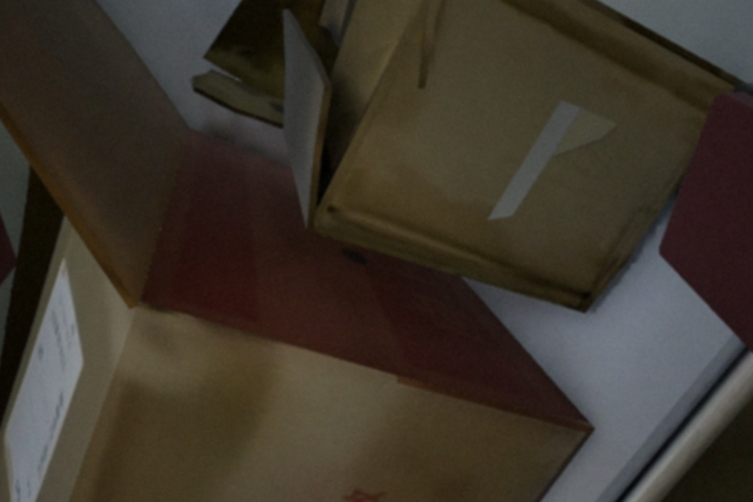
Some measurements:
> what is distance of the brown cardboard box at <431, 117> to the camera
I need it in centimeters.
It's roughly 19.8 cm from the lens.
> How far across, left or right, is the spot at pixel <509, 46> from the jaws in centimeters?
About 6.3 cm to the right, I think.
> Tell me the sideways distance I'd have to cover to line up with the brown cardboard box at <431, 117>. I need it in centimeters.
About 3.9 cm to the right, I think.
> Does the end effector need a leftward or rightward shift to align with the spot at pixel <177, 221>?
From what I can see, left.
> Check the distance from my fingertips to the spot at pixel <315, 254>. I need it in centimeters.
roughly 20.4 cm
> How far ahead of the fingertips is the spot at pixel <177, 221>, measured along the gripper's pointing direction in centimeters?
14.7 cm in the pointing direction.
